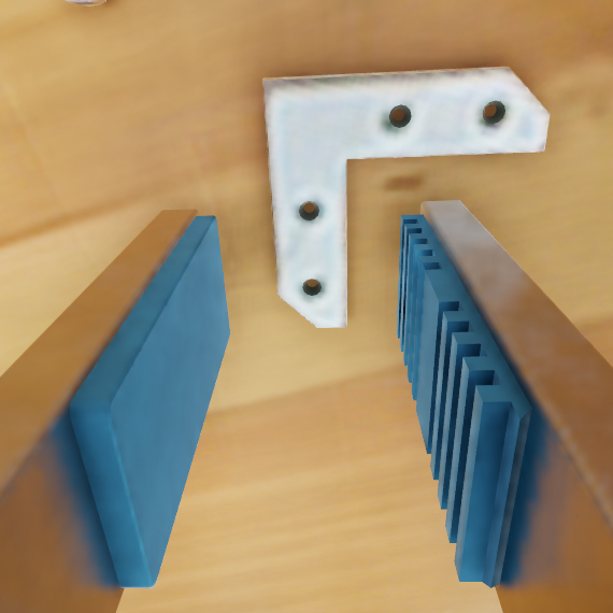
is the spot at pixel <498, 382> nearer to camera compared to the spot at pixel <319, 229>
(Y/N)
Y
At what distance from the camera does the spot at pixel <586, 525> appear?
Roughly 3 centimetres
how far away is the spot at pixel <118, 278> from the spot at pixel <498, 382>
Roughly 4 centimetres
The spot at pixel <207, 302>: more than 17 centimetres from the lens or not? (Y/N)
N
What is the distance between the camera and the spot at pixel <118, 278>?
Roughly 6 centimetres
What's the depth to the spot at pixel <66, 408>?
Roughly 4 centimetres
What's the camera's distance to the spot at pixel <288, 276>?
Roughly 10 centimetres
